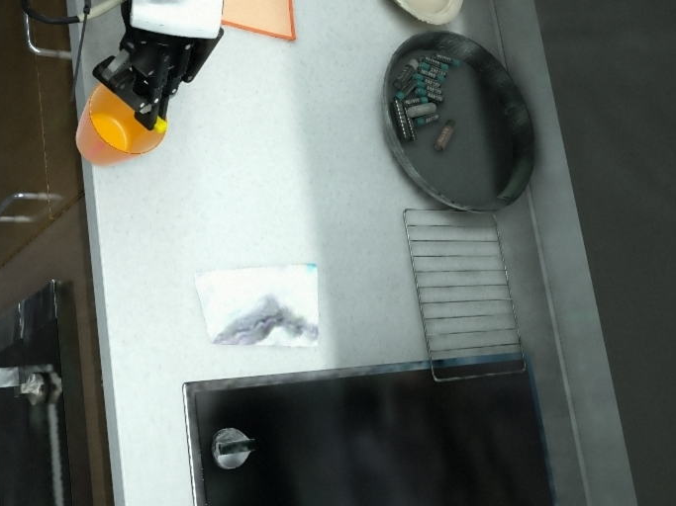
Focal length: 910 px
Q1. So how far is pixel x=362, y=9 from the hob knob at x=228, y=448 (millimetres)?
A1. about 609 mm

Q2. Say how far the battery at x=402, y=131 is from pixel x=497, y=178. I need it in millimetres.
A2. about 174 mm

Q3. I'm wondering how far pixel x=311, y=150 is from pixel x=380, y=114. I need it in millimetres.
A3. about 129 mm

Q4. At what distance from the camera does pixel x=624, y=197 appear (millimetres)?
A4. about 436 mm

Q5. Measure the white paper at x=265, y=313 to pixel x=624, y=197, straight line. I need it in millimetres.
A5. about 605 mm

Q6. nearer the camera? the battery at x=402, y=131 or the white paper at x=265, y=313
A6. the white paper

